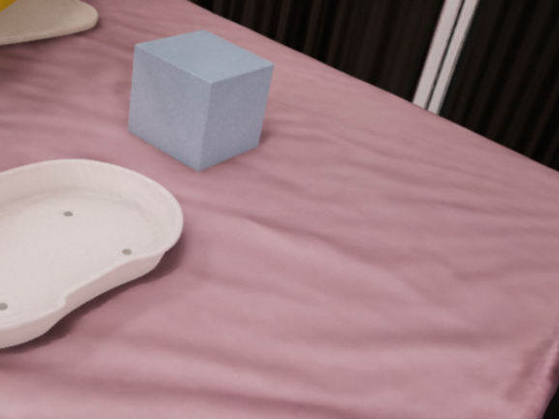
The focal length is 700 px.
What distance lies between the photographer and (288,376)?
348mm

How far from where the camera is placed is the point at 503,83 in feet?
3.310

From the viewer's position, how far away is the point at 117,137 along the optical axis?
513 millimetres

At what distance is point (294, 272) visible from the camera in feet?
1.377

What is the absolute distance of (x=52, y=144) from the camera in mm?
488

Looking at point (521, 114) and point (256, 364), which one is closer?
point (256, 364)

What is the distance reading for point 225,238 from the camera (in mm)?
434

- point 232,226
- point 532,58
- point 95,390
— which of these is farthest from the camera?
point 532,58

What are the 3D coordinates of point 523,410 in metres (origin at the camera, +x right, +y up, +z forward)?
(0.124, -0.102, 0.361)

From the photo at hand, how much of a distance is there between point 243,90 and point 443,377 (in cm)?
23.6

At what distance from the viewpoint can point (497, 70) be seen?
1019 mm

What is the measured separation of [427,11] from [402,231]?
0.715 m

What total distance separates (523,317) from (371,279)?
0.094 meters

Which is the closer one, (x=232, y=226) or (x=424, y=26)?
(x=232, y=226)

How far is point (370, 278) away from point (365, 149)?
0.171 meters

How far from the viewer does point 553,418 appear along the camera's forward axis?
0.952 meters

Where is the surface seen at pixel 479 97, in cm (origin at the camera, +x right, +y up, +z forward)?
(29.8, 16.7, 105.6)
